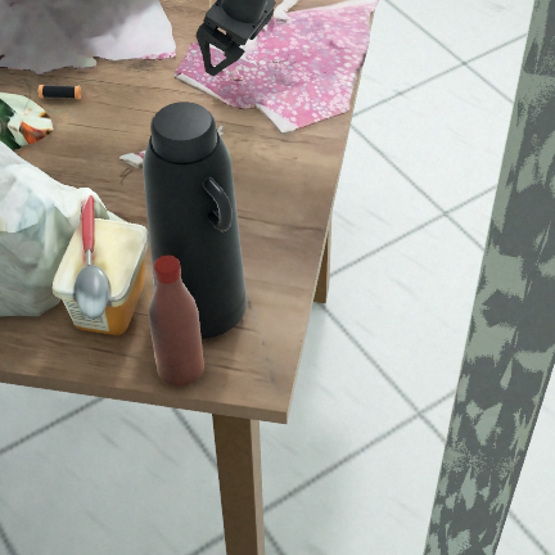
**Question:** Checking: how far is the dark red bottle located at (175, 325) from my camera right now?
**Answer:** 1.17 m

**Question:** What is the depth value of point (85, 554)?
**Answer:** 1.97 m

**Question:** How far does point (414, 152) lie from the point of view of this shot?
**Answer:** 2.64 m

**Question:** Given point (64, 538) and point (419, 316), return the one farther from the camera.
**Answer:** Point (419, 316)

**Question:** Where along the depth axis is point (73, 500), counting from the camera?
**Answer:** 2.04 m

